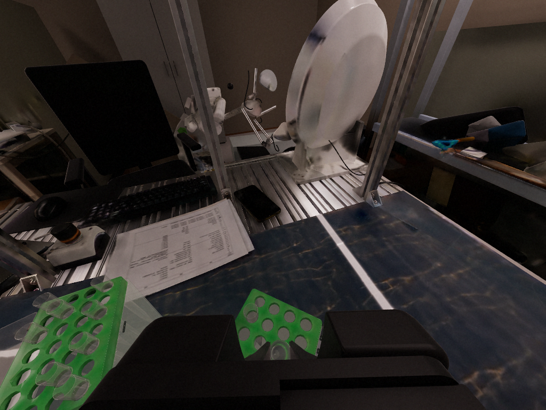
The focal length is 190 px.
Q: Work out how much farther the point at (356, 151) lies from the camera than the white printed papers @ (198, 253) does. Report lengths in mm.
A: roughly 244 millimeters
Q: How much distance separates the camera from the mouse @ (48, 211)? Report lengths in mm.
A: roughly 534 millimeters
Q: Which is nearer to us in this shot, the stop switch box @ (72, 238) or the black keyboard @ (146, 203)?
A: the stop switch box
